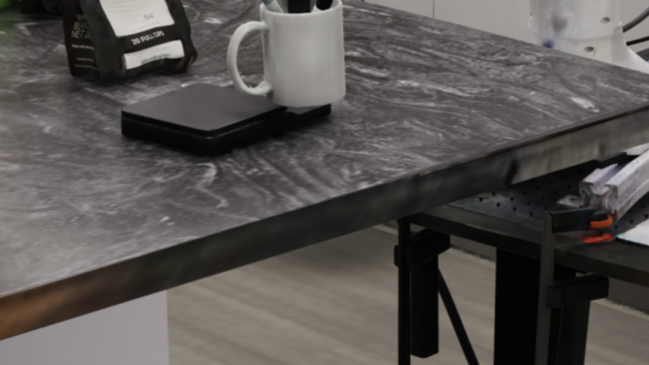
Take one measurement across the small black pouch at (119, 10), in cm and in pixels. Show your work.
Actual size ≈ 13.3 cm
Opposite edges: (62, 17), (182, 4)
Size in pixels = √((182 - 62)² + (17 - 4)²) = 121 px
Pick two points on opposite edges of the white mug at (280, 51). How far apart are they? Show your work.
Actual size ≈ 11.6 cm
Opposite edges: (227, 53), (343, 49)
Size in pixels = √((343 - 227)² + (53 - 49)²) = 116 px
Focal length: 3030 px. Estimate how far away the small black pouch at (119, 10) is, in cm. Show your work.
Distance from the camera = focal length × actual size / size in pixels = 3030 × 13.3 / 121 = 333.0 cm
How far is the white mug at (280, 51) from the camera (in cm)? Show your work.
Distance from the camera = focal length × actual size / size in pixels = 3030 × 11.6 / 116 = 303.0 cm
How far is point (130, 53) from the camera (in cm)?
323.8
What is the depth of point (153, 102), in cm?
307.0
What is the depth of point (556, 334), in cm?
355.8
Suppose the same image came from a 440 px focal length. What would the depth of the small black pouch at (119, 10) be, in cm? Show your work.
Distance from the camera = focal length × actual size / size in pixels = 440 × 13.3 / 121 = 48.4 cm
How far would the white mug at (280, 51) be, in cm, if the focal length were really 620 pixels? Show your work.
Distance from the camera = focal length × actual size / size in pixels = 620 × 11.6 / 116 = 62.0 cm
